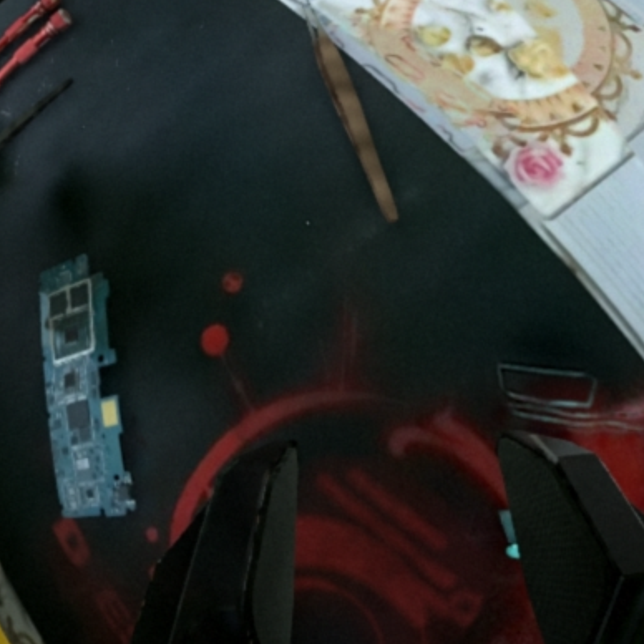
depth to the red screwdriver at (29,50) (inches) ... 11.3
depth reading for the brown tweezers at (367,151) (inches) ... 8.2
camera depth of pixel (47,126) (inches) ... 10.7
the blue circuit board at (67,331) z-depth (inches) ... 9.1
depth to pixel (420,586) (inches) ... 6.7
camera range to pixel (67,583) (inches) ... 8.3
